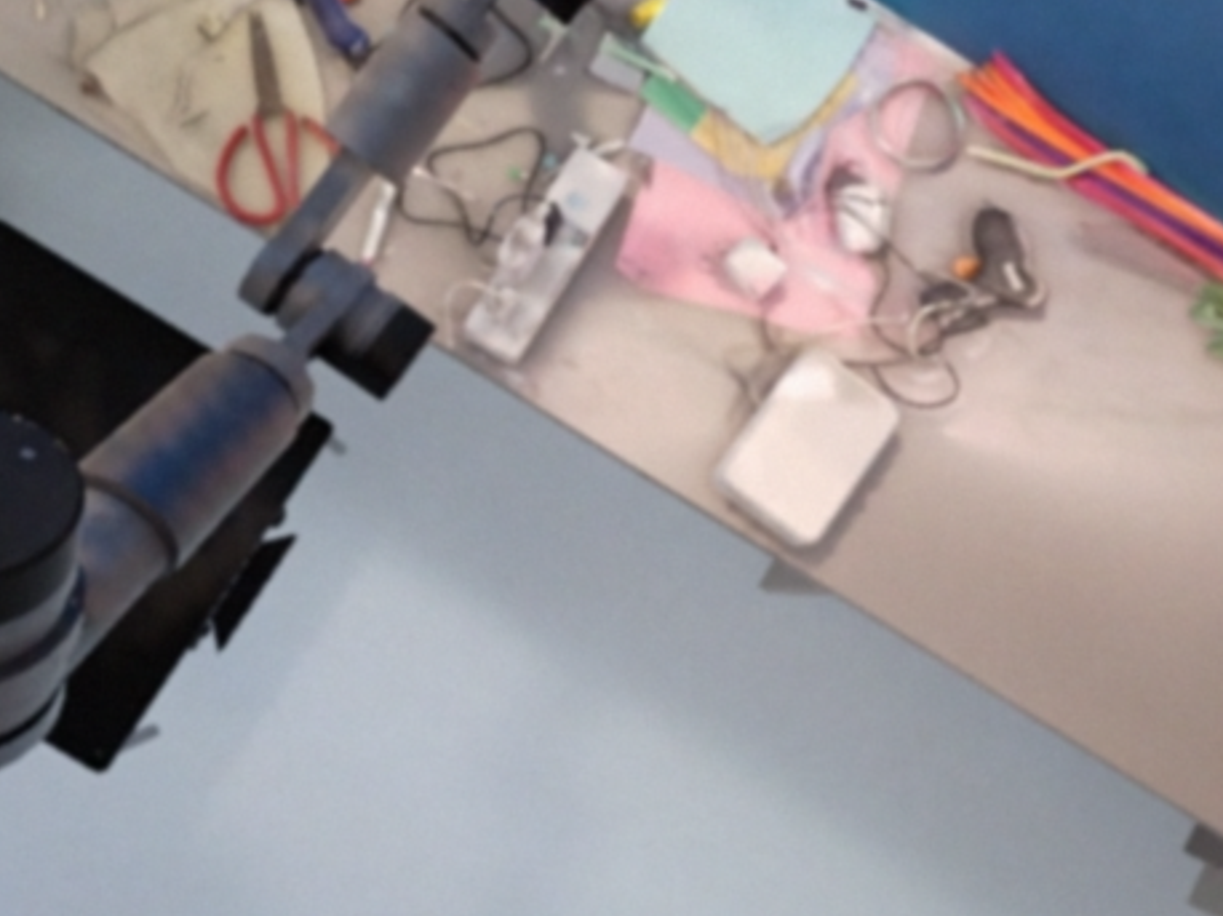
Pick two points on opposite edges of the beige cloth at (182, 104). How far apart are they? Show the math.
True size ≈ 18.6 cm
Endpoints: (107, 120), (319, 77)
Size in pixels = sqrt((319 - 107)^2 + (120 - 77)^2) = 216 px
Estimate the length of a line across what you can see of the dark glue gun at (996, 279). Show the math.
True size ≈ 8.9 cm
Endpoints: (956, 259), (1044, 303)
Size in pixels = sqrt((1044 - 956)^2 + (303 - 259)^2) = 98 px
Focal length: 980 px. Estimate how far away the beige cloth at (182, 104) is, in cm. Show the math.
Distance = focal length * true size / size in pixels = 980 * 18.6 / 216 = 84.4 cm
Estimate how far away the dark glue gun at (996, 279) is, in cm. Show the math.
Distance = focal length * true size / size in pixels = 980 * 8.9 / 98 = 89.0 cm
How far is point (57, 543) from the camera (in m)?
0.316
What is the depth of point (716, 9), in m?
0.914
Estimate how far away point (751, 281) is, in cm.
87.1
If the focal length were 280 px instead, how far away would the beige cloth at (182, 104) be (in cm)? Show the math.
Distance = focal length * true size / size in pixels = 280 * 18.6 / 216 = 24.1 cm
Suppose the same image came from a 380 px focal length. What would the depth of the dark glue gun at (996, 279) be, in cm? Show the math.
Distance = focal length * true size / size in pixels = 380 * 8.9 / 98 = 34.5 cm
